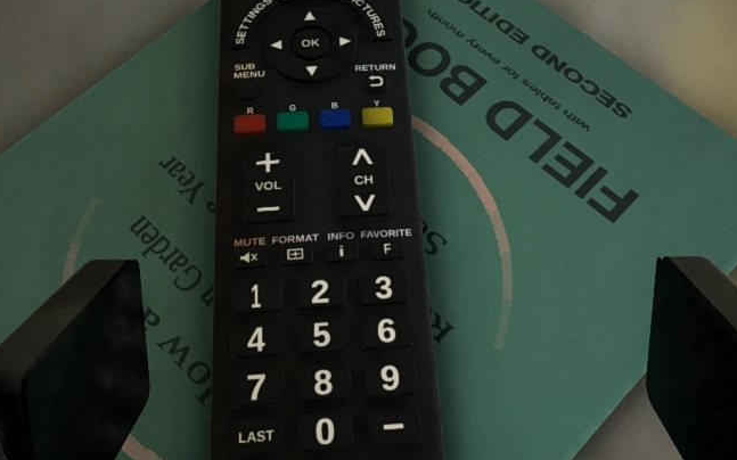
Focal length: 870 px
If I'm looking through this camera, how far away is pixel (602, 267) (centimeters)? Answer in JSON. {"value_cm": 21.9}
Depth estimate for pixel (186, 432), please. Give it in centimeters. Answer in JSON. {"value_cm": 20.4}
How far is pixel (275, 232) from me, looking through this camera (centimeters)? Answer in JSON. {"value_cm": 20.5}
